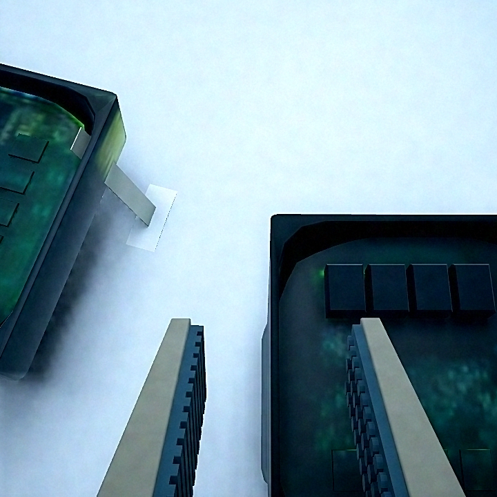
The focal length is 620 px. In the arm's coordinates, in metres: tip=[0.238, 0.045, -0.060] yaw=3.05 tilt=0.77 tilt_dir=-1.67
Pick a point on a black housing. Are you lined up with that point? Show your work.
Black housing: at (25, 337)
Going straight down, the gripper lands at: (273, 373)
Error right in the picture ≈ -0.068 m
Error up in the picture ≈ 0.012 m
Picture right, in the arm's axes = (cos(yaw), sin(yaw)) = (cos(3.05), sin(3.05)) = (-0.996, 0.091)
Picture up, in the arm's axes = (-sin(yaw), cos(yaw)) = (-0.091, -0.996)
Move = error right × picture right + error up × picture up = -0.068 × (-0.996, 0.091) + 0.012 × (-0.091, -0.996) = (0.067, -0.018) m
Target = tip + move = (0.238, 0.045) + (0.067, -0.018) = (0.305, 0.027) m
Distance to move = √(0.067² + (-0.018)²) = 0.069 m
Lined up (within 0.02 m)? 0.069 ≥ 0.02, so no
